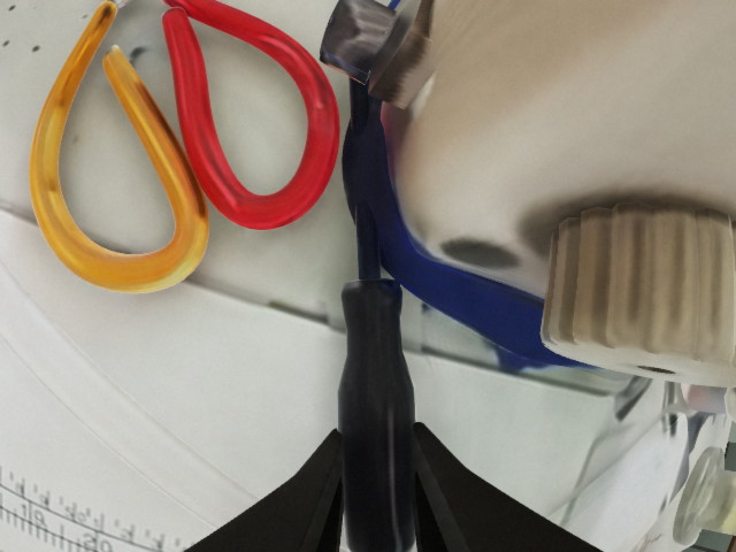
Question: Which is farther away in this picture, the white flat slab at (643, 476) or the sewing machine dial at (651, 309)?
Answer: white flat slab

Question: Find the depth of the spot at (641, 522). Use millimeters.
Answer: 144

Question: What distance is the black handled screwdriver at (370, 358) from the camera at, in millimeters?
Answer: 101

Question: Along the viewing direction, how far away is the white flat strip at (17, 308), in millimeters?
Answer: 80

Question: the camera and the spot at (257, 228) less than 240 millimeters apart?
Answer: yes

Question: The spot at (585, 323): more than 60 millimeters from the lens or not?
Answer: no

